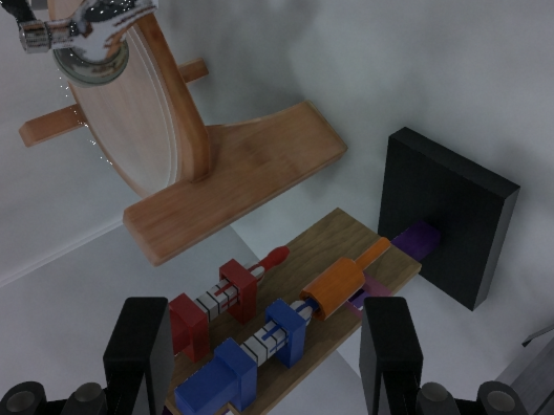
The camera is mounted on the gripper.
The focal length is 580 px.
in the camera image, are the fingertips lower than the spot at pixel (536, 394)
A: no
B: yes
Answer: A
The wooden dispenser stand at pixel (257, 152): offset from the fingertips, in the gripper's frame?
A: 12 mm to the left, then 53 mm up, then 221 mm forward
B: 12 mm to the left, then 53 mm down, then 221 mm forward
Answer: B
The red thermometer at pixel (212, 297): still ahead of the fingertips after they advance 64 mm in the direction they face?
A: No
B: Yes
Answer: B
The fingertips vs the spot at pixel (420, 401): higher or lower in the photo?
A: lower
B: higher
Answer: B
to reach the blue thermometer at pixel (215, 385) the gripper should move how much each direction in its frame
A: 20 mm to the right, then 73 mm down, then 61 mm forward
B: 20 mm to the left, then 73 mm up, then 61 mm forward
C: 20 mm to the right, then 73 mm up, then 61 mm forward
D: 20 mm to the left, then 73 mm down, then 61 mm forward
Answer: D
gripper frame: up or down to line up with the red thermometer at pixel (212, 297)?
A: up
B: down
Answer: B
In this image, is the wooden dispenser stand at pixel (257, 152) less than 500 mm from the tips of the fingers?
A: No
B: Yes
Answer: B
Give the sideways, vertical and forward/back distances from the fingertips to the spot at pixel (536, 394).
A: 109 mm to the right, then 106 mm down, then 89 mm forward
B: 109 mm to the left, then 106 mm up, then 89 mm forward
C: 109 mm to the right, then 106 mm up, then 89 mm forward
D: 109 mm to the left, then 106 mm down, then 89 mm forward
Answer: A
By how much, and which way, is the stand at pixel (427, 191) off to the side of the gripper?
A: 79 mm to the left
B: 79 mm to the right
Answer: B
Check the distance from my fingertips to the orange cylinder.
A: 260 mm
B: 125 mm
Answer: B
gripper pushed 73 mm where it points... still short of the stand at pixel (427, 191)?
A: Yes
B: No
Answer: A
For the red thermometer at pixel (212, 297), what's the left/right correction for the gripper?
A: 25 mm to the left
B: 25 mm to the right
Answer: A
